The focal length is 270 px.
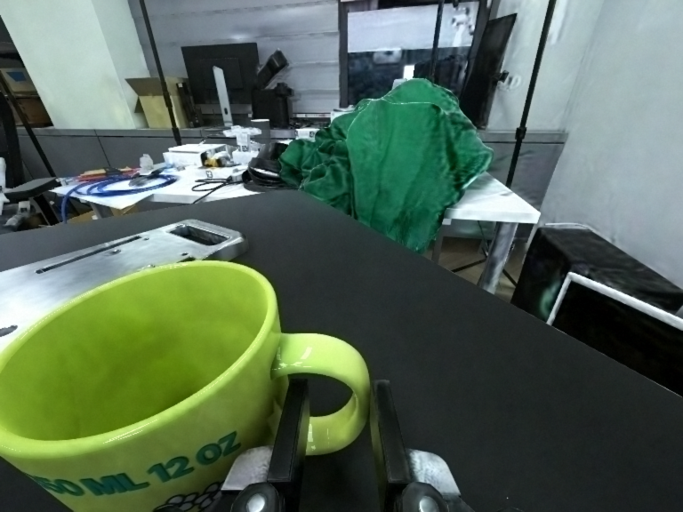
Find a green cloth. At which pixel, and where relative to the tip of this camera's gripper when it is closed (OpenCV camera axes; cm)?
(393, 136), offset (10.9, -30.7, 44.5)

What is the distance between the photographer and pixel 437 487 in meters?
0.071

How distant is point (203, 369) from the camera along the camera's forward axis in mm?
161

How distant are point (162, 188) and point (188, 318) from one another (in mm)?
726

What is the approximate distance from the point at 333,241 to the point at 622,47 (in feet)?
5.419

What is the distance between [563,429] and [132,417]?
23.3 cm

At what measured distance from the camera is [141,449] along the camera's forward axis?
0.213 ft

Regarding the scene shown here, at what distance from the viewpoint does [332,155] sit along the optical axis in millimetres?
593

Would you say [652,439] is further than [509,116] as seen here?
No

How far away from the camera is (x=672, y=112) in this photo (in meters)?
0.892

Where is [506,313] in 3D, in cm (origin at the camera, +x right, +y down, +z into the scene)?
(14.6, 5.1, 23.6)

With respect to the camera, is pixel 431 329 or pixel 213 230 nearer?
pixel 431 329

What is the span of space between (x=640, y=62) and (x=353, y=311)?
160.5cm

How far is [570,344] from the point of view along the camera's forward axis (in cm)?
20.5

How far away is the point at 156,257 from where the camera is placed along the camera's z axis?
0.955 feet

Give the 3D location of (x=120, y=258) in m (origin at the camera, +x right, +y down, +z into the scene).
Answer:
(-0.241, 0.002, 0.290)

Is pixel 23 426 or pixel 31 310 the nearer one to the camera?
pixel 23 426

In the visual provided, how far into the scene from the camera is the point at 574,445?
14.4cm
